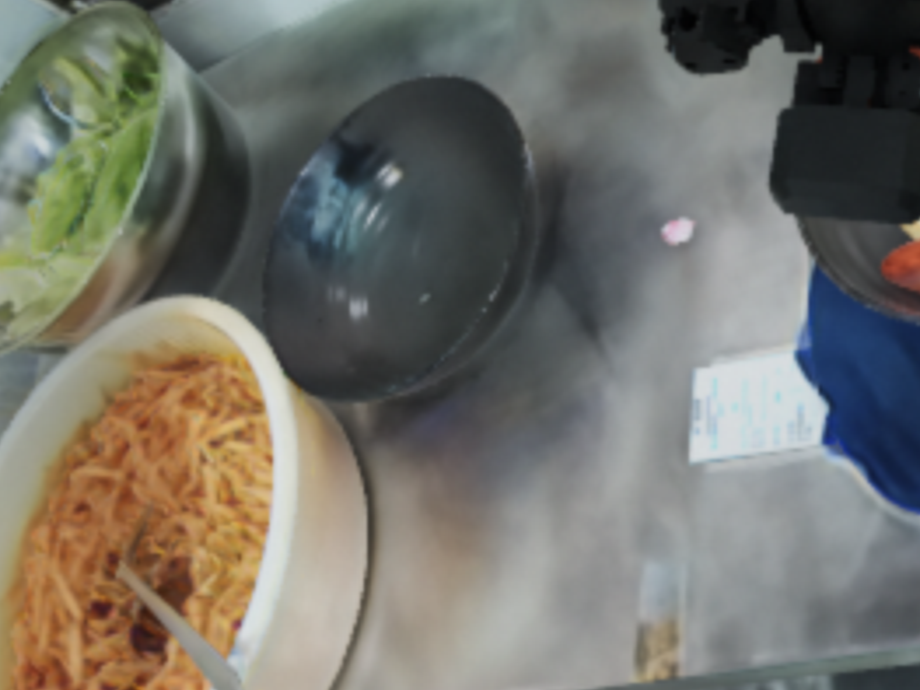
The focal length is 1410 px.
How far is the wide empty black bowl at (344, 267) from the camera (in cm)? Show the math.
Physical size ≈ 23.5 cm
Edges: (325, 402), (484, 84)
Apparent size = √((484 - 325)² + (402 - 84)²) = 356 px
Distance from the camera = focal length · physical size / apparent size = 1410 · 23.5 / 356 = 93.1 cm
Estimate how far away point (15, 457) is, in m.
1.079
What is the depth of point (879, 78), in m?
0.590
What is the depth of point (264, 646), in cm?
84.3
